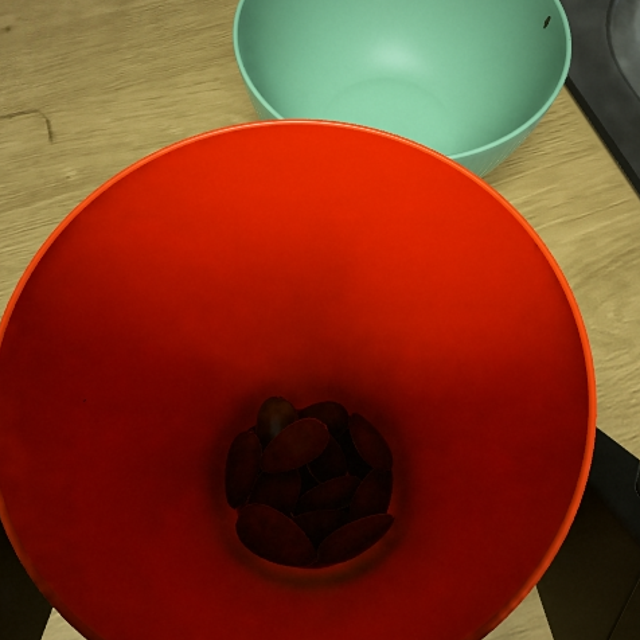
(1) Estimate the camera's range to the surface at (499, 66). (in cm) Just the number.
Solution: 29.4
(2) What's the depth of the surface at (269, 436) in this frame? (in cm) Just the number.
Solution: 17.5
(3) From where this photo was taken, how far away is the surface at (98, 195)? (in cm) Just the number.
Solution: 8.8
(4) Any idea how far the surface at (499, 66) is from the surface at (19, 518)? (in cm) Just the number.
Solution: 30.0
